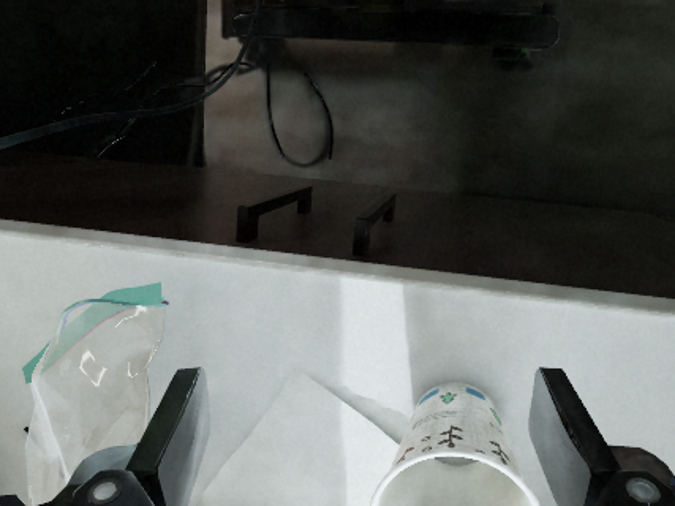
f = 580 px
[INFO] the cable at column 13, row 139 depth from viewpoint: 53.6 centimeters
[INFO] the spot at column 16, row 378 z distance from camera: 46.9 centimeters
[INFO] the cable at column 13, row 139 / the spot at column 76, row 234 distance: 15.4 centimeters
